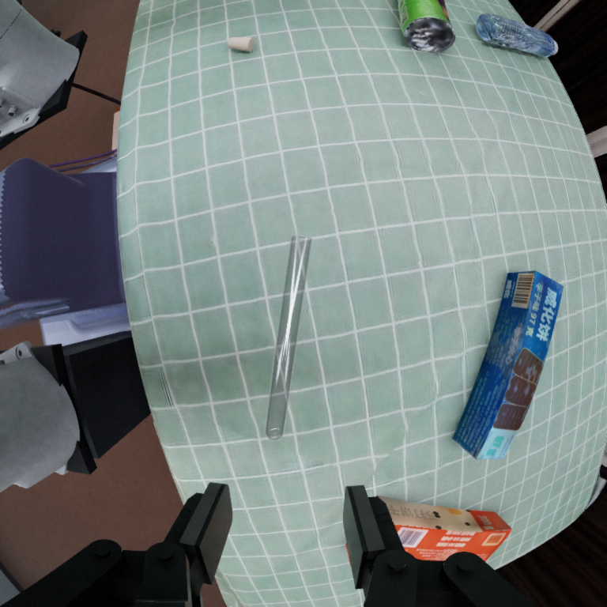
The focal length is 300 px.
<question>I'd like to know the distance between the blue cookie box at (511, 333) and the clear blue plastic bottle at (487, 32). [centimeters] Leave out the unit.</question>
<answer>43.7</answer>
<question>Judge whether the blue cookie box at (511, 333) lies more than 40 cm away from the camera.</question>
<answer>No</answer>
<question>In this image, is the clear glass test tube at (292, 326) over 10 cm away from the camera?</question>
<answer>Yes</answer>
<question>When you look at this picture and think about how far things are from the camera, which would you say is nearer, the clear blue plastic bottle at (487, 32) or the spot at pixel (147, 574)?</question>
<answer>spot at pixel (147, 574)</answer>
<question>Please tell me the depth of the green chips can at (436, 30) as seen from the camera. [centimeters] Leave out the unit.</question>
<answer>22.2</answer>
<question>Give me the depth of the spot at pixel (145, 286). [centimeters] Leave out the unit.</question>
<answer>26.5</answer>
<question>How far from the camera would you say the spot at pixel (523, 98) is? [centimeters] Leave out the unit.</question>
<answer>27.2</answer>
